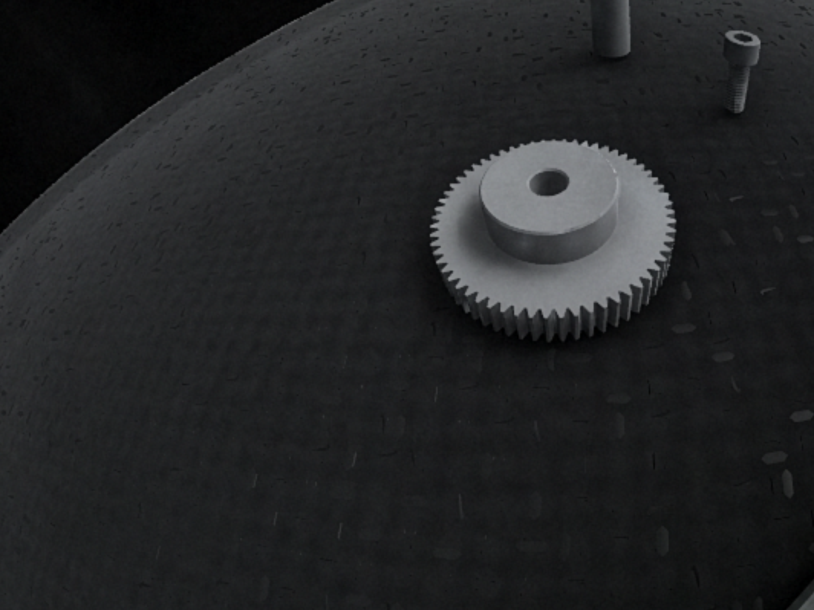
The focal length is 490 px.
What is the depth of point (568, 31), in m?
0.210
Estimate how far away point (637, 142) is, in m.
0.150
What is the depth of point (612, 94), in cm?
17.0
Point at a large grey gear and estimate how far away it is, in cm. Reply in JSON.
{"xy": [545, 210], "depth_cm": 10.7}
